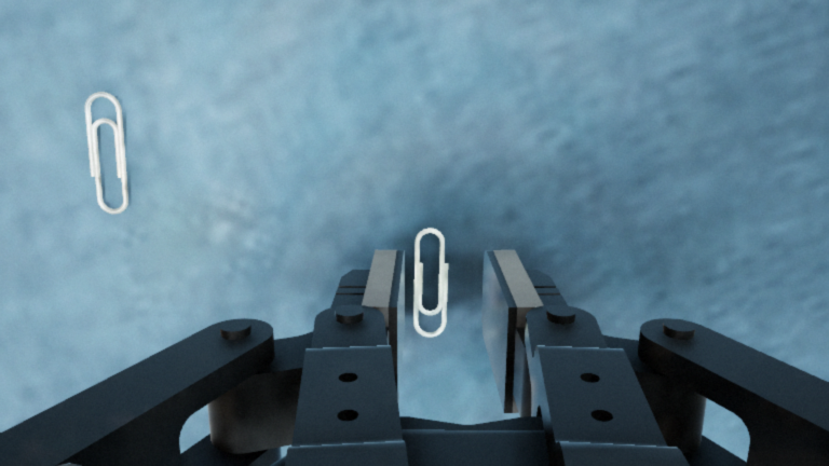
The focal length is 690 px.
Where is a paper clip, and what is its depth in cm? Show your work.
Pixel: (443, 282)
Edges: (429, 337), (431, 228)
Size in the image = √((431 − 429)² + (337 − 228)²) = 109 px
True size ≈ 2.8 cm
Distance = focal length × true size / size in the image = 690 × 2.8 / 109 = 17.7 cm
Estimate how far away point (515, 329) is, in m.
0.127
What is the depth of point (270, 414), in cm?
11.3
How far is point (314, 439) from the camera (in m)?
0.075
